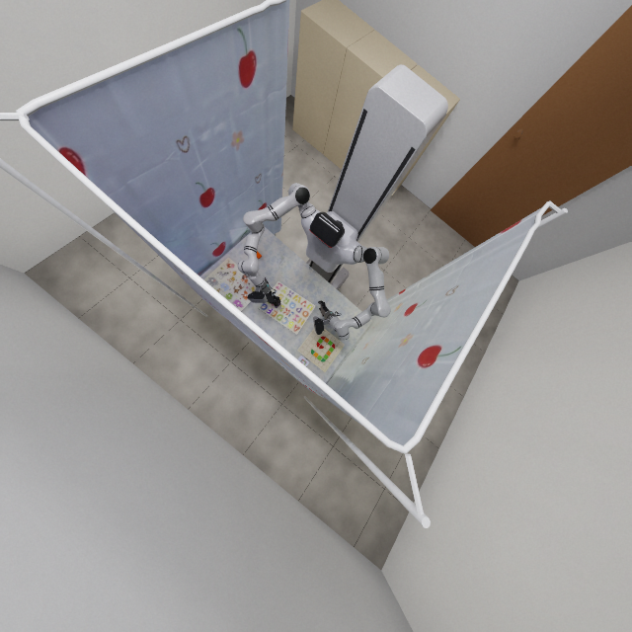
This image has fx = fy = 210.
- Could you estimate how far the alphabet peg puzzle board near column 269, row 309 is from the camera? Round it. Reply in plain English.
- Its depth is about 1.3 m.
- In this image, which is closer: the spot at pixel column 397, row 489 or the animal peg puzzle board near column 218, row 290? Reply in plain English.
- The spot at pixel column 397, row 489 is closest.
- Quick one: depth of the beige wooden grid board near column 312, row 342? Round it. Reply in plain English.
- 1.3 m, roughly.
- If you stretched a string from the alphabet peg puzzle board near column 269, row 309 straight to the spot at pixel column 397, row 489, how long would it be? Round it. Reply in plain English.
- 1.1 m
- Which has the larger depth value, the spot at pixel column 299, row 344 or the spot at pixel column 156, row 369? Reply in plain English.
- The more distant is the spot at pixel column 156, row 369.
- Guess how far the spot at pixel column 298, row 294 is from the lens. Round it. Reply in plain English.
- I'd estimate 1.4 m.
